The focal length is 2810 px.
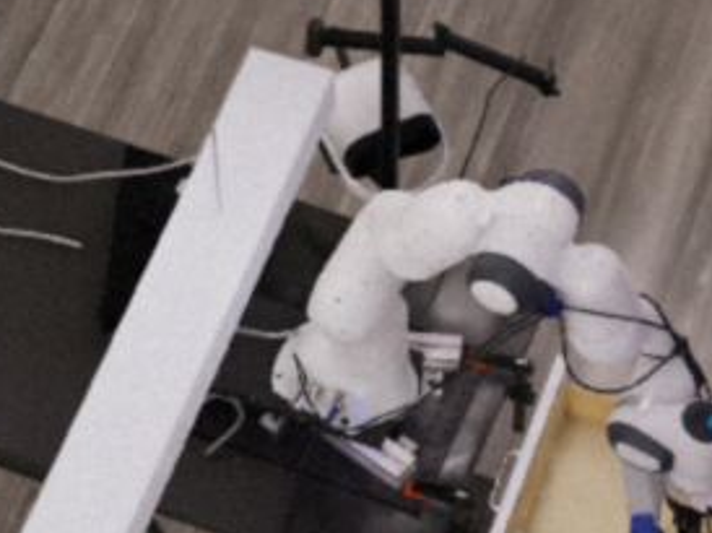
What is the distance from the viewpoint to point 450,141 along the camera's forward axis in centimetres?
556.5

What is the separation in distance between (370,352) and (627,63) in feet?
5.591

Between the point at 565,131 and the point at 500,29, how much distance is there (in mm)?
281

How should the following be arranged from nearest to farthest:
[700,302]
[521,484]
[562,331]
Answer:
1. [562,331]
2. [521,484]
3. [700,302]

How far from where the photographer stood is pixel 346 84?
436.0 cm

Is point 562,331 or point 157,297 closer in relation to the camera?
point 157,297

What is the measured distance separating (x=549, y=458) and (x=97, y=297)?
767 millimetres

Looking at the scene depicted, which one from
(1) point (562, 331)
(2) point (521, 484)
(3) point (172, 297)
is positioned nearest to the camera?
(3) point (172, 297)

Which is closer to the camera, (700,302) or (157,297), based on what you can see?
(157,297)

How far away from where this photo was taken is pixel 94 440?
8.404 ft

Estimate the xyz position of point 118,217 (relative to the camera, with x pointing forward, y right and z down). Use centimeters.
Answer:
(452.0, -38.2, -7.9)

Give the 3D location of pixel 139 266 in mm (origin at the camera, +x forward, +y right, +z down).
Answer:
(4468, -345, 0)

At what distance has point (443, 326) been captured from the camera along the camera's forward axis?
175.35 inches

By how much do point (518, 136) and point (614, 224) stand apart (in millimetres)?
278

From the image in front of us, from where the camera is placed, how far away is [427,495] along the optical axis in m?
4.253

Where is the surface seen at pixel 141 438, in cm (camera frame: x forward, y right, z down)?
(256.3, -19.6, 15.6)

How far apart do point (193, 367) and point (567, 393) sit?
5.932 ft

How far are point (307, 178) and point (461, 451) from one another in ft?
4.273

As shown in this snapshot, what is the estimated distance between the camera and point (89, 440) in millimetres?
2561

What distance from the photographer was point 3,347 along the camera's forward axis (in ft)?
14.568

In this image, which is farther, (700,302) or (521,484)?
(700,302)

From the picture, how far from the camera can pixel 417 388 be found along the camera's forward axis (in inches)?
169.94

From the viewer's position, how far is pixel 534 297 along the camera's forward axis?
3736 millimetres
